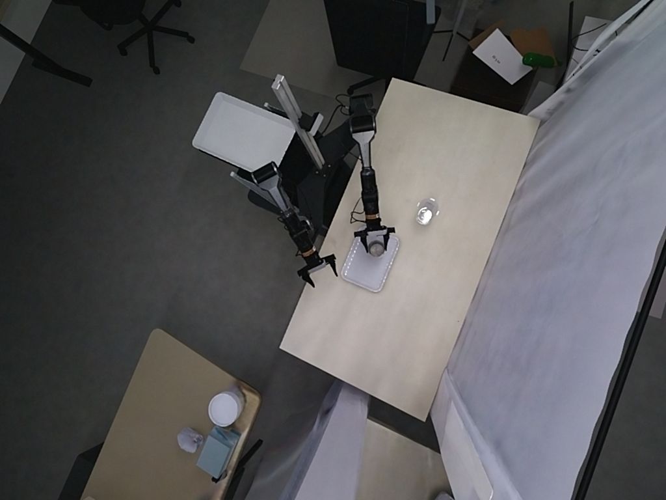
Looking through the camera, point (209, 119) is about 171 centimetres away.
In this photo, of point (378, 213) and point (304, 194), the more distant one is point (304, 194).
Relative to the camera, the clear plastic pitcher at pixel (426, 214) sits at a depth of 149 centimetres.
The range from the camera to point (324, 297) is 156 centimetres.
The distance from the camera to point (410, 372) is 146 centimetres.
The distance between the lens and point (399, 281) is 152 centimetres.
The image puts point (350, 129) at a depth of 124 centimetres.
